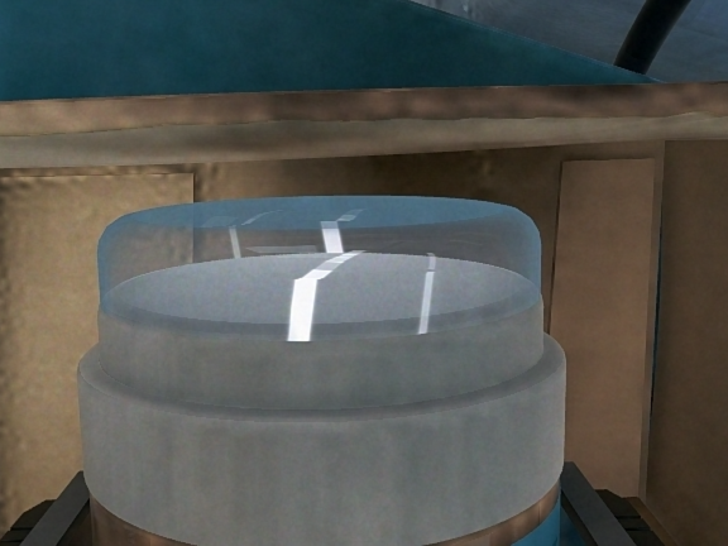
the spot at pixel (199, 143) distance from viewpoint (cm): 15.8
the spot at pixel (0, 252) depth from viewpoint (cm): 26.2
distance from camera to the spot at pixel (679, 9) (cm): 27.0
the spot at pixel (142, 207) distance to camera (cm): 26.2
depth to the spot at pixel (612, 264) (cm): 27.2
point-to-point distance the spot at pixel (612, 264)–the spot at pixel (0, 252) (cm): 19.4
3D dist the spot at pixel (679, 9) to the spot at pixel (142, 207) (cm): 18.1
